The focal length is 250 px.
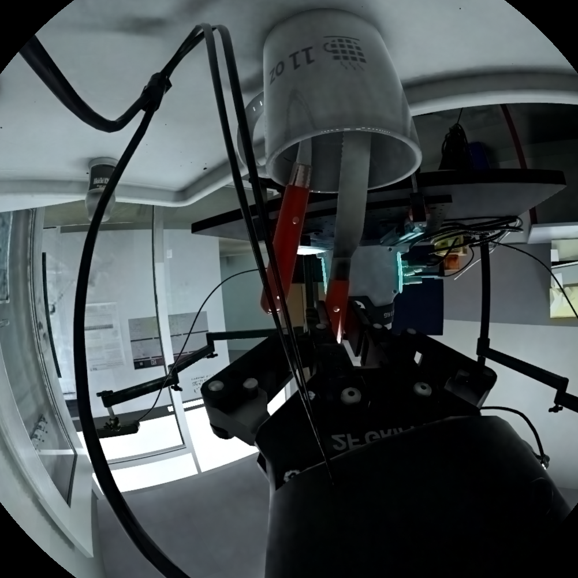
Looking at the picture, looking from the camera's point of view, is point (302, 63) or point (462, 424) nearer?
point (462, 424)

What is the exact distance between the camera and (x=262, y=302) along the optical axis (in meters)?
0.163

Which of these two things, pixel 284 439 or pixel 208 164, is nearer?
pixel 284 439

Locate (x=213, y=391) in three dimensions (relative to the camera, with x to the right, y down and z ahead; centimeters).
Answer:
(-2.6, 3.6, 8.0)

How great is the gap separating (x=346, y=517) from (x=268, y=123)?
0.138 m

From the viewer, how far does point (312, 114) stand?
0.262ft

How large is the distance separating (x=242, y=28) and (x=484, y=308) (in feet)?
2.590

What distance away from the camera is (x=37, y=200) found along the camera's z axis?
23.6cm

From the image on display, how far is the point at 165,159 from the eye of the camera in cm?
24.2

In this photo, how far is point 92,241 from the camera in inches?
3.22

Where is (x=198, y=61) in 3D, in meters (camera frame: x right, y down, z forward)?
(-0.061, -0.152, 0.108)

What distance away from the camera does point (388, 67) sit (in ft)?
0.260

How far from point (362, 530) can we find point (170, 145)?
0.303 meters

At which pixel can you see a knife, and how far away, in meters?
(347, 238), 0.142 meters

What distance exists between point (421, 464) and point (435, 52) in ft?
0.703

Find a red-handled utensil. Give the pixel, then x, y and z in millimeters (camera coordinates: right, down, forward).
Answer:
(287, 254), at (-1, -21, 151)

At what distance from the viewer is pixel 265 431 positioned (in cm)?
6.6

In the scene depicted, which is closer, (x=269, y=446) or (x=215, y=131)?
(x=269, y=446)

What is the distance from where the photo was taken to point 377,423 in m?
0.068
